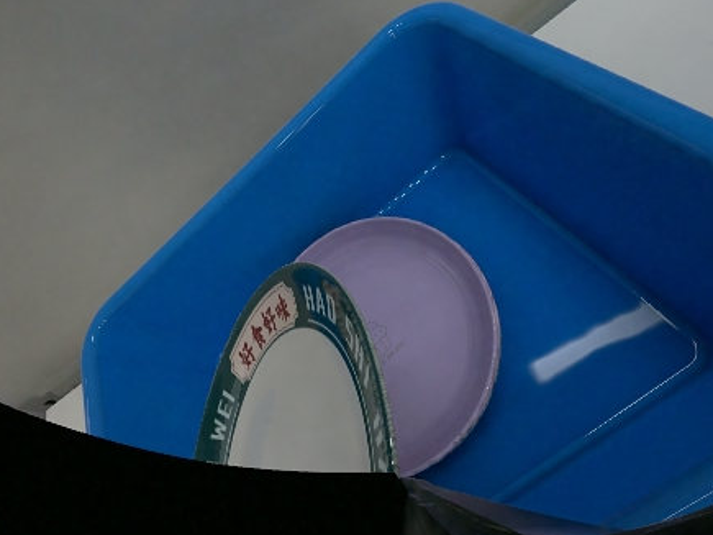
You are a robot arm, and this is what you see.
**Question:** Judging by depth only, is the point at (161,463) nearer to the viewer than the point at (638,493)? (yes/no)
**Answer:** Yes.

**Question:** Depth check: is the point at (227,64) in front of the point at (667,383) from the camera's point of view? (yes/no)
**Answer:** No.

**Question:** In this photo, does the point at (27,517) lie less than 4 centimeters from the point the shot was taken from? (yes/no)
**Answer:** Yes.

